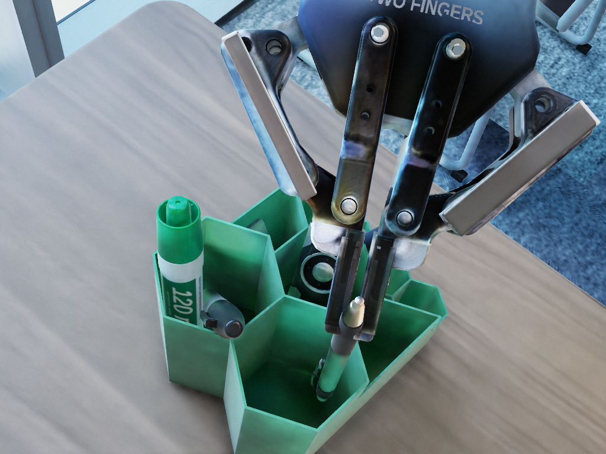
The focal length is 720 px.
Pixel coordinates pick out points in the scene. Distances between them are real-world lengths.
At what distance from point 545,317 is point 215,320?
22.7 cm

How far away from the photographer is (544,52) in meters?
1.58

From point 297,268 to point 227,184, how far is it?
102mm

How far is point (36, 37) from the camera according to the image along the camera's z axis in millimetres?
1128

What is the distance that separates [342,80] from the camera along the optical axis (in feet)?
0.79

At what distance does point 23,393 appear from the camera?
358 mm

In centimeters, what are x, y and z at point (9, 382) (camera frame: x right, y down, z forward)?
(-14.7, 7.8, 36.0)

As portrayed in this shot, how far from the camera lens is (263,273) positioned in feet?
1.13

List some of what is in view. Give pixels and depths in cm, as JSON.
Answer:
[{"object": "pen", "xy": [339, 353], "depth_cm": 26.4}]

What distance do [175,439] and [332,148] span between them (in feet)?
0.67

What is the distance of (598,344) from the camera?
41.1cm

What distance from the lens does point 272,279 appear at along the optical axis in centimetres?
32.6

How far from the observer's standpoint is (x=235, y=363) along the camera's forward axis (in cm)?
29.0

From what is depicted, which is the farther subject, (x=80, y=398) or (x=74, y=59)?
(x=74, y=59)

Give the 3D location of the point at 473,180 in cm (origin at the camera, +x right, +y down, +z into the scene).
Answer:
(6.2, -1.7, 26.1)

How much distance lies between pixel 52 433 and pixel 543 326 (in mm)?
272

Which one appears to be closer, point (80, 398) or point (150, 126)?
point (80, 398)

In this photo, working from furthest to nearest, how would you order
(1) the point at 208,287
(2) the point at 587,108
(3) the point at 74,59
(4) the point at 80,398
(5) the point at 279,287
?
1. (3) the point at 74,59
2. (1) the point at 208,287
3. (4) the point at 80,398
4. (5) the point at 279,287
5. (2) the point at 587,108
